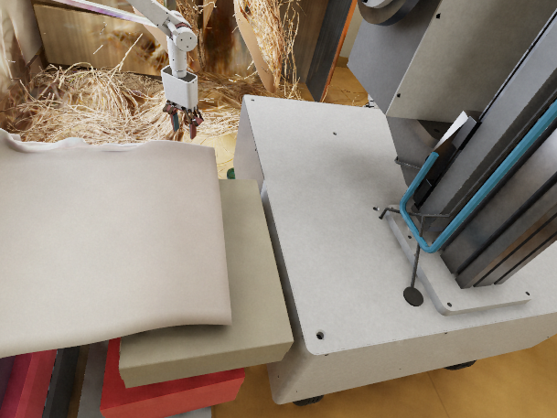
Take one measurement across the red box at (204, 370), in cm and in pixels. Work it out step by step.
True span ≈ 16.8 cm
Edge pixels: (124, 384), (283, 357)
Span in the image = √((283 − 124)² + (384 − 357)²) = 161 px
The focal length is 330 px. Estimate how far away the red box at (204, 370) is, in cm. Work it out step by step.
Distance from the camera = focal length × true span ÷ span in the image = 330 × 16.8 ÷ 161 = 34.4 cm
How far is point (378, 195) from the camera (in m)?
0.590
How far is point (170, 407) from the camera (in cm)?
46.1
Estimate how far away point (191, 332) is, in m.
0.337
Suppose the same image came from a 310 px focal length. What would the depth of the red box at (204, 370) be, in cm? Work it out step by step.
Distance from the camera = focal length × true span ÷ span in the image = 310 × 16.8 ÷ 161 = 32.3 cm
